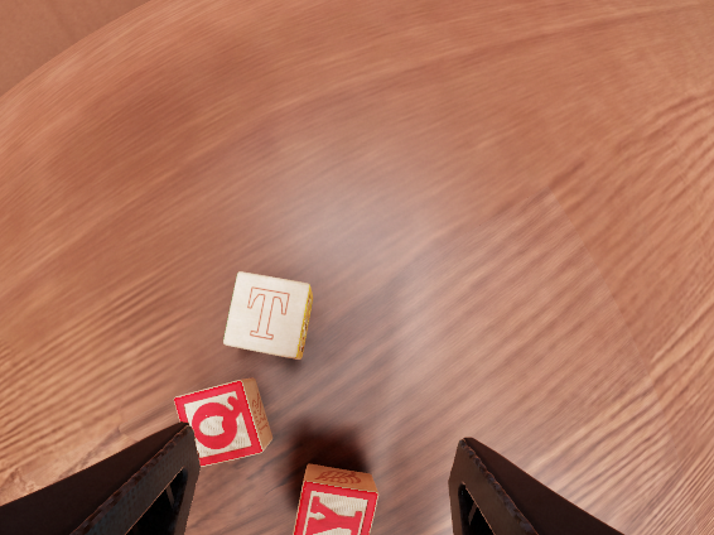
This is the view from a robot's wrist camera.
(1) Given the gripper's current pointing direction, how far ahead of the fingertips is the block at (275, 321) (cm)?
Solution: 7.0cm along the approach axis.
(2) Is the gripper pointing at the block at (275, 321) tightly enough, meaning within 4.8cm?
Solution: Yep
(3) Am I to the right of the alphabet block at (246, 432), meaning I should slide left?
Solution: Yep
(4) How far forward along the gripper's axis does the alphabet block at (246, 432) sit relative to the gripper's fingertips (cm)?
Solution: 4.8cm.
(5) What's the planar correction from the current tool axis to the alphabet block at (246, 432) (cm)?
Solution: The gripper should go 3.3cm to the left and 2.8cm down.
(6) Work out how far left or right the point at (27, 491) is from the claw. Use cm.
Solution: Roughly 17.2cm to the left.
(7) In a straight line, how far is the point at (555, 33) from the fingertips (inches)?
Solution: 12.1in from the fingertips.
